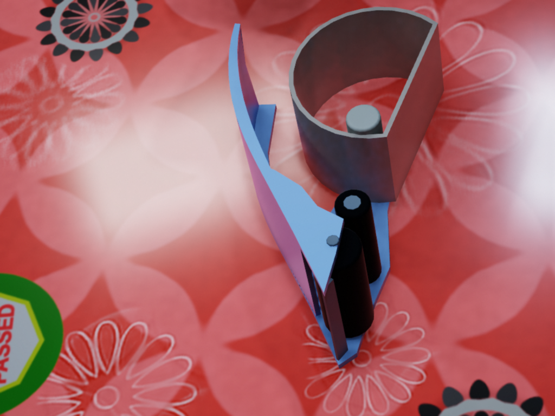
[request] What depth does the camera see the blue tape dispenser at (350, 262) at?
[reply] 590 mm
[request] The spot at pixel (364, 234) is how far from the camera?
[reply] 617 mm
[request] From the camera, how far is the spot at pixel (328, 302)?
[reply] 592 mm
